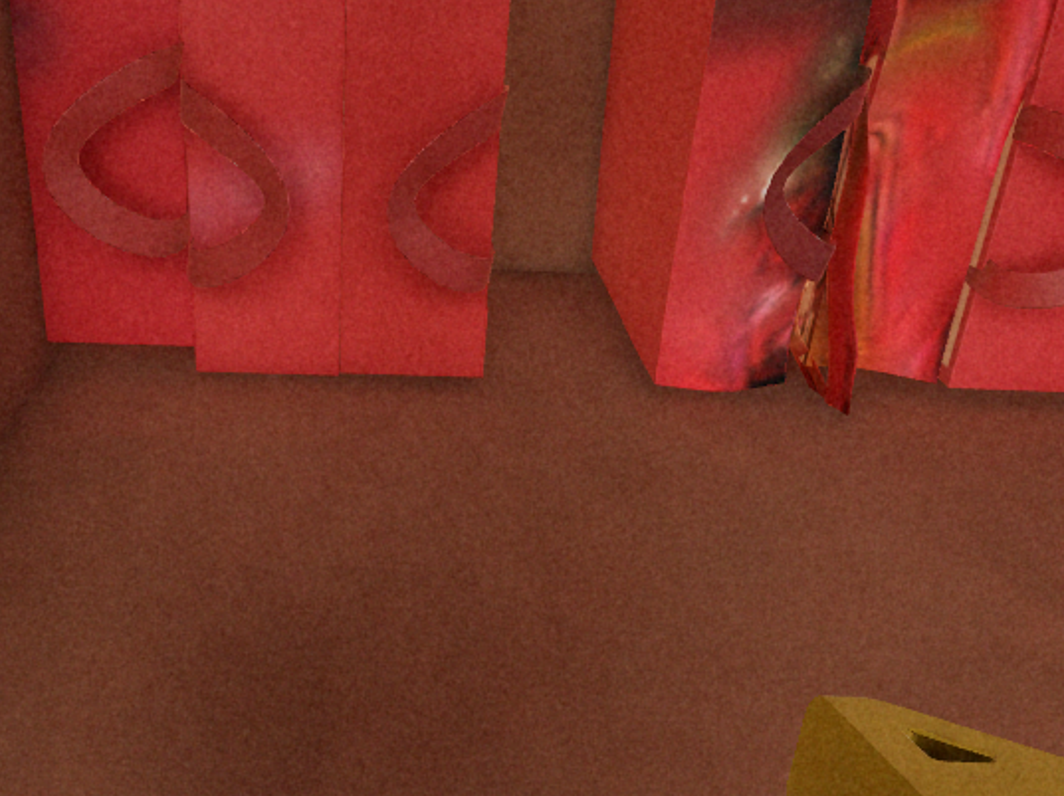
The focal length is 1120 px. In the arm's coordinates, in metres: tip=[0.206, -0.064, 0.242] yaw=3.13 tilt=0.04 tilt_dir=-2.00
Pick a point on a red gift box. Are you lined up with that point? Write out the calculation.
Red gift box: pixel (86, 38)
Where the gripper would land: (389, 53)
Offset right in the picture ~ -0.105 m
Offset up in the picture ~ 0.000 m
Picture right, in the arm's axes = (cos(yaw), sin(yaw)) = (cos(3.13), sin(3.13)) = (-1.000, 0.012)
Picture up, in the arm's axes = (-sin(yaw), cos(yaw)) = (-0.012, -1.000)
Move = offset right * picture right + offset up * picture up = -0.105 * (-1.000, 0.012) + 0.000 * (-0.012, -1.000) = (0.105, -0.001) m
New position = tip + move = (0.206, -0.064) + (0.105, -0.001) = (0.311, -0.065) m
Distance to move = sqrt(0.105**2 + (-0.001)**2) = 0.105 m
Lined up (within 0.02 m)? 0.105 >= 0.02, so no
